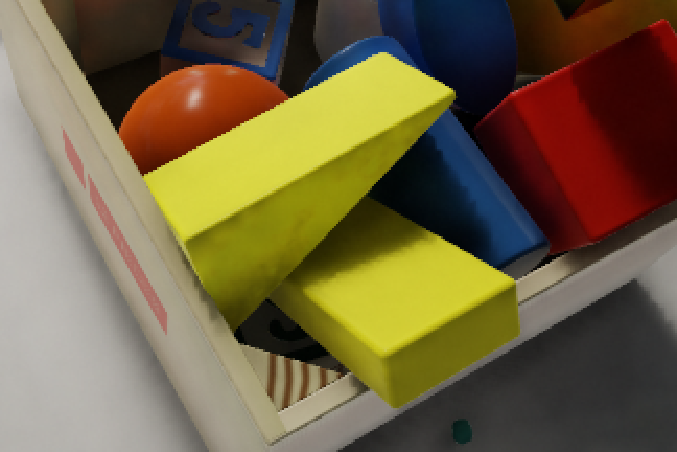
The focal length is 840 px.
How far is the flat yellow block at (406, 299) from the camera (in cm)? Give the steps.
Real size ≈ 3.1 cm
Edge pixels: (346, 367), (455, 245)
Size in the image = sqrt((455 - 346)^2 + (367 - 245)^2) = 164 px
Depth = focal length * real size / size in the image = 840 * 3.1 / 164 = 15.9 cm
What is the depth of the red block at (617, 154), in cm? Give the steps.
Real size ≈ 3.3 cm
Edge pixels: (568, 66), (650, 213)
Size in the image = sqrt((650 - 568)^2 + (213 - 66)^2) = 168 px
Depth = focal length * real size / size in the image = 840 * 3.3 / 168 = 16.5 cm
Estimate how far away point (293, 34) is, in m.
0.260
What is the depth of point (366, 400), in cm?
16.3
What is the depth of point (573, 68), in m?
0.168
